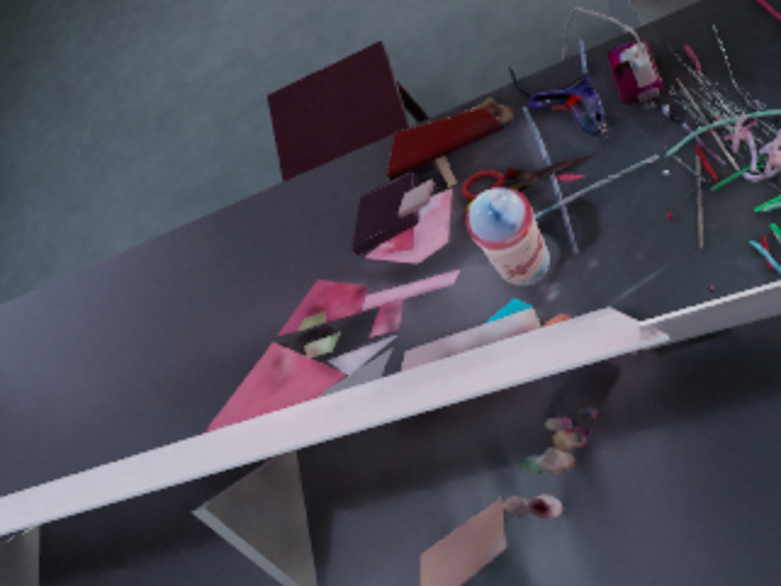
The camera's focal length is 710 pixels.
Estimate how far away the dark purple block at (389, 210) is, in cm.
125.5
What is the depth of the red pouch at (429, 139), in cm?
124.1
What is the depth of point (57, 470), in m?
1.39
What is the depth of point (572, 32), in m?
2.13
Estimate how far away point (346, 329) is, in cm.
123.4
